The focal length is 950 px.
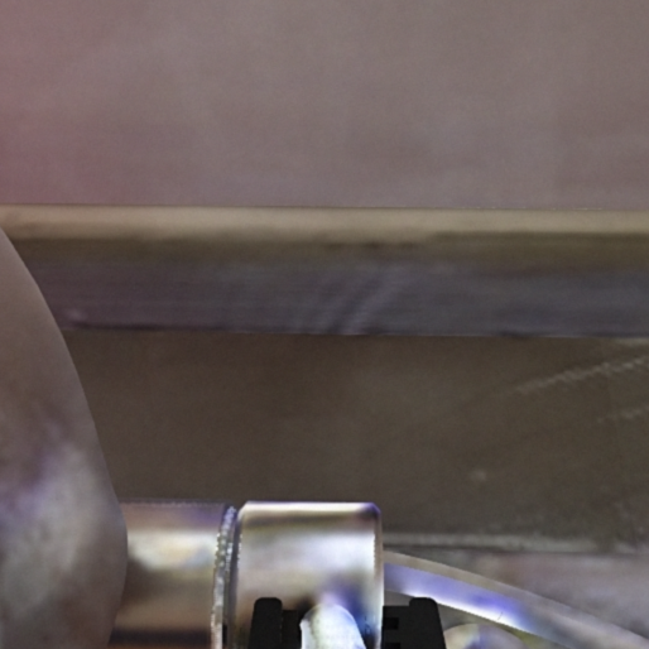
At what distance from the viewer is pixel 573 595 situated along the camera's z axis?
0.262 m

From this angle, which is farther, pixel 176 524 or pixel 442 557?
pixel 442 557

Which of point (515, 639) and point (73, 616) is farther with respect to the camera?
point (515, 639)

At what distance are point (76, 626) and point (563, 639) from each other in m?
0.137

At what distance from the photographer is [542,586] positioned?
10.39 inches

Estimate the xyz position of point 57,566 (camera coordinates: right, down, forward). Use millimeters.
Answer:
(-36, 33, 128)

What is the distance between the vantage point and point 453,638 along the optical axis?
0.204 metres

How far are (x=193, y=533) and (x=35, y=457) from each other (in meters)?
0.062

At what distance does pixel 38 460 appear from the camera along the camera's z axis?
113 millimetres

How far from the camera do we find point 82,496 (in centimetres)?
13.0

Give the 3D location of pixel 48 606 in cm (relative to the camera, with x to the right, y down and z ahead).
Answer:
(-3.8, 3.9, 13.2)

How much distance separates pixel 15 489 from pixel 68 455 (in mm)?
13

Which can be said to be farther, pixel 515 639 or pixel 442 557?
pixel 442 557

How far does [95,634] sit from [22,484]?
5.4 cm

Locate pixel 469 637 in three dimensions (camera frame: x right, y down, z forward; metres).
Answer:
(0.031, 0.067, 0.204)

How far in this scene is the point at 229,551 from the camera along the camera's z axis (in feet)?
0.555

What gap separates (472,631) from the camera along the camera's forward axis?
205 millimetres

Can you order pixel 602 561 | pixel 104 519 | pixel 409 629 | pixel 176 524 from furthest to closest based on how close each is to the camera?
1. pixel 602 561
2. pixel 176 524
3. pixel 104 519
4. pixel 409 629

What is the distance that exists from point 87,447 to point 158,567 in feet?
0.138

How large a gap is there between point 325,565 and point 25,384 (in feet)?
0.246

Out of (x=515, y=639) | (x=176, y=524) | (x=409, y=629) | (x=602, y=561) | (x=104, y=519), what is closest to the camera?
(x=409, y=629)

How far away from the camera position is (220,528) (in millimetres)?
170

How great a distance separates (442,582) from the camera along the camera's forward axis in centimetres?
23.5
